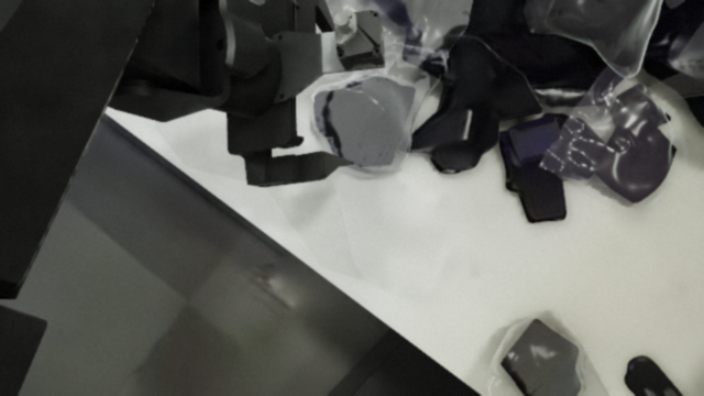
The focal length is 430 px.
[request] The clear plastic packaging at column 629, row 146 and the point at column 9, row 185: which one is nearer to the camera?
[reply] point at column 9, row 185
[request] Is the point at column 671, row 288 out past 20 cm from the camera? True or false?
[reply] true
[request] Is the point at column 83, row 184 less than 98 cm from the camera? True or false?
[reply] false
[request] is the point at column 120, row 116 nearer to camera compared to the point at column 690, row 22
True or false?
[reply] false
[request] Depth estimate for the point at column 252, row 387, please. (Unit: cm) Just the number.
[reply] 117.0
[request] distance camera the point at column 109, row 256
(Unit: cm) Just the number.
[reply] 121.6
[request] Find the distance between the point at column 690, row 22 and the clear plastic packaging at column 629, row 146. (Unit: cm) Just the number.
[reply] 12.0
